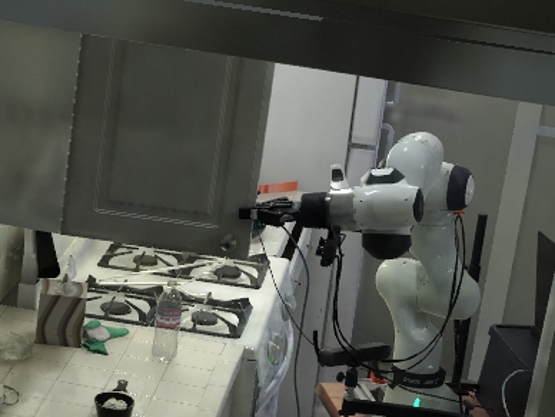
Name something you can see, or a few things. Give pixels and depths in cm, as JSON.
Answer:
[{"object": "striped tissue box", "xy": [63, 315], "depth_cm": 399.7}, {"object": "clear plastic water bottle", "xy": [168, 327], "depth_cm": 398.3}, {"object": "green cloth", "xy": [107, 333], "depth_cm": 409.1}, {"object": "burner grate", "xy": [241, 305], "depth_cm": 445.6}, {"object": "small black pot", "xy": [105, 414], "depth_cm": 361.9}]

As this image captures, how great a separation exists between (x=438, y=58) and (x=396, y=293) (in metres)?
1.956

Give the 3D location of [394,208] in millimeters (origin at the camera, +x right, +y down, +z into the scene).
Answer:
(223, 0, 3246)

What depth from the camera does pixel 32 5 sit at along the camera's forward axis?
2065 mm

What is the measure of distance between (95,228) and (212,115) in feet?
1.089

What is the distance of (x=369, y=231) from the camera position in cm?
336.0

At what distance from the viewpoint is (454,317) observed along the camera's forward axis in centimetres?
391.1

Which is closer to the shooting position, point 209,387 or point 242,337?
point 209,387

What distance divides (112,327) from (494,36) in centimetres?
229.9

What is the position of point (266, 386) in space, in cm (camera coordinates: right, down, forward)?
(-2.9, 47.4, 451.2)

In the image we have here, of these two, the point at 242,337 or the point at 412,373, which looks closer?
the point at 412,373

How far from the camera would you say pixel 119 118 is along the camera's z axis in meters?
3.295

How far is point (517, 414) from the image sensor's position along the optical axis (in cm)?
406.5

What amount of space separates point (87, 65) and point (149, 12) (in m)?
1.236

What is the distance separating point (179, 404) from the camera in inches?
149.14

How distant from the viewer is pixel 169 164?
10.880ft

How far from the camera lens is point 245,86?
10.724 feet
